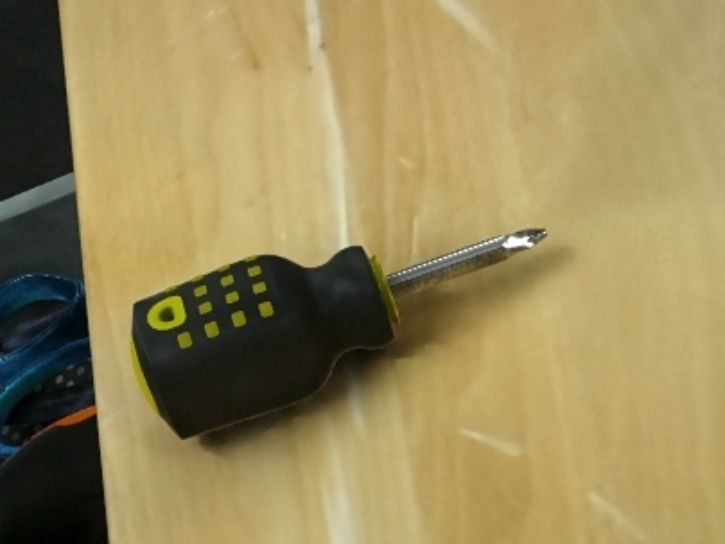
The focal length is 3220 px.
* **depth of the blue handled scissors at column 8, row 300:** 99cm
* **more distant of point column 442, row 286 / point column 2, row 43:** point column 2, row 43
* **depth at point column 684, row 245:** 73cm
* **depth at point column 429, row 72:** 81cm
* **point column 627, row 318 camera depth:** 72cm
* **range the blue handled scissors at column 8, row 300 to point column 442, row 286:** 27cm
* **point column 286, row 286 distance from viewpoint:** 73cm
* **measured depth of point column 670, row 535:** 67cm
